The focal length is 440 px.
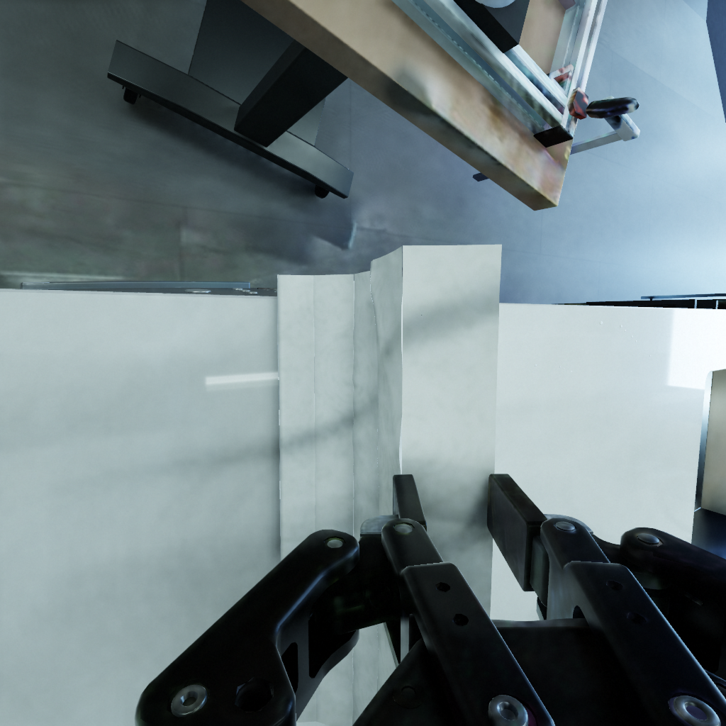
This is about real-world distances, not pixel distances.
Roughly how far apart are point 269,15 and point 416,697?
20.46 inches

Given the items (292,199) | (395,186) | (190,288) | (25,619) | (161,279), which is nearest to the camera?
(25,619)

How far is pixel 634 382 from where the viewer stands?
0.521 metres

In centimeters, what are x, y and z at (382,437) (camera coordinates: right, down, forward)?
(0.8, 3.2, 18.9)

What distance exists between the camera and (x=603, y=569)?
0.090 meters

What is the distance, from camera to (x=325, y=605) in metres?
0.106

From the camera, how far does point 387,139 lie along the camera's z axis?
131.6 cm

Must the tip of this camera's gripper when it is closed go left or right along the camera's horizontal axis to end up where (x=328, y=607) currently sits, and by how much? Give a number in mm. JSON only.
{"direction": "left", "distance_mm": 40}

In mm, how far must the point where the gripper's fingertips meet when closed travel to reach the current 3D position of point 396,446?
27

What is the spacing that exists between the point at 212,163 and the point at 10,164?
390 mm

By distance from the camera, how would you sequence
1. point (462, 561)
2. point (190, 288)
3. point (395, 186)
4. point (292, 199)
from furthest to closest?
point (395, 186), point (292, 199), point (190, 288), point (462, 561)

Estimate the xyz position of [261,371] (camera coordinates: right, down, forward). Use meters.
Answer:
(-0.060, 0.005, 0.261)

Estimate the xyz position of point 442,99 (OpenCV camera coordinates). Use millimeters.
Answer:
(90, -299, 496)

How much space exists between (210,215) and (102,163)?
0.236m

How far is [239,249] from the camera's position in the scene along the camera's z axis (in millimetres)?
1101

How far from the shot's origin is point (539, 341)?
410 millimetres

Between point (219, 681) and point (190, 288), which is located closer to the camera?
point (219, 681)

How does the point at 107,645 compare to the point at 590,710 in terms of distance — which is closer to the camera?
the point at 590,710

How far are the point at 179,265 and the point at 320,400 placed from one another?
89.9 cm

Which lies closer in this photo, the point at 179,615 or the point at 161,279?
the point at 179,615

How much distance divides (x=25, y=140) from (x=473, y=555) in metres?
1.105

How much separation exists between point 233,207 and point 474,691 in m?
1.159

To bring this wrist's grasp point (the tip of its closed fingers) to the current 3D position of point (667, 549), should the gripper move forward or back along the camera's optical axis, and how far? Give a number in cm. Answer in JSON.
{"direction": "back", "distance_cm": 5.6}

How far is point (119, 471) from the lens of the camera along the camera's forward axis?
224mm

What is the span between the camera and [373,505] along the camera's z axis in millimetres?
243

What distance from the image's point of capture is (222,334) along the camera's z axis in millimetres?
246

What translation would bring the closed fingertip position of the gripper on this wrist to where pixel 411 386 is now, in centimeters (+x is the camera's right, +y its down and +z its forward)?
(-1.4, -4.2, -0.2)
